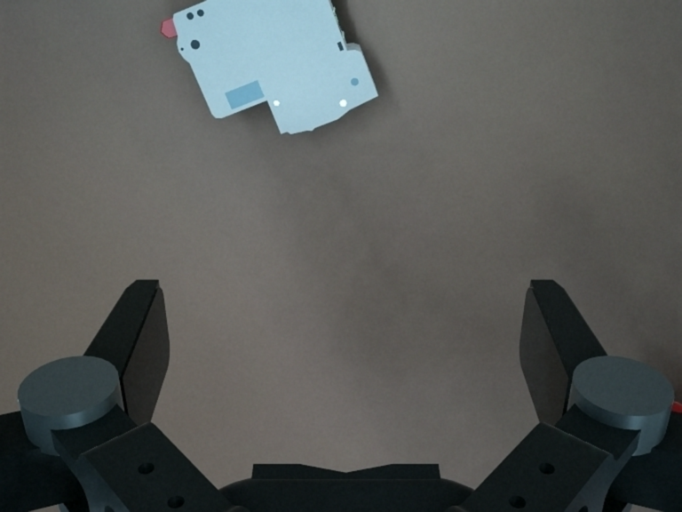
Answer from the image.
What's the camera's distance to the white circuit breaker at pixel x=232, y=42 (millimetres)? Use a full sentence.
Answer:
The white circuit breaker at pixel x=232, y=42 has a depth from the camera of 320 millimetres.
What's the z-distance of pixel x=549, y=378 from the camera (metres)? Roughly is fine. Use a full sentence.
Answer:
The z-distance from the camera to pixel x=549, y=378 is 0.16 metres.
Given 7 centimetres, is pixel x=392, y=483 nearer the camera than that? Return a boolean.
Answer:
false
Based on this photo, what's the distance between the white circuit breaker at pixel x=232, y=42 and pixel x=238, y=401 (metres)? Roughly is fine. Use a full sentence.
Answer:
In the real scene, the white circuit breaker at pixel x=232, y=42 and pixel x=238, y=401 are separated by 0.19 metres, point to point.
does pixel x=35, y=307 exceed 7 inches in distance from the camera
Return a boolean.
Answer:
true
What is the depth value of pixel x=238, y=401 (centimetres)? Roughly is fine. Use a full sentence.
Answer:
Relative to the camera, pixel x=238, y=401 sits at a depth of 42 centimetres.
